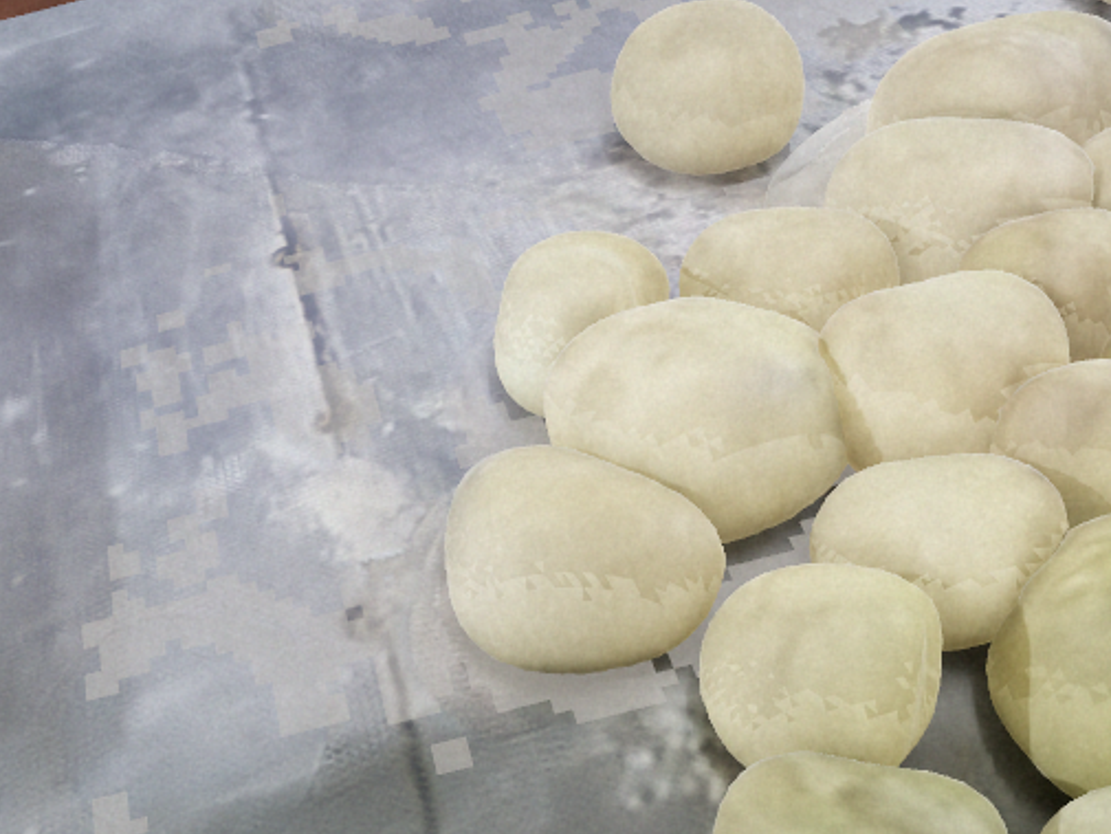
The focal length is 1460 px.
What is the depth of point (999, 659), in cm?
34.9
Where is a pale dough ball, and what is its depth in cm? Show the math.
Position in the image: (727, 56)
Endpoints: (612, 98), (802, 75)
Size in pixels = √((802 − 612)² + (98 − 75)²) = 191 px
Real size ≈ 6.4 cm
Depth = focal length × real size ÷ size in pixels = 1460 × 6.4 ÷ 191 = 48.9 cm
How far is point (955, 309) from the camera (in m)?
0.375
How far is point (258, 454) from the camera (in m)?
0.462
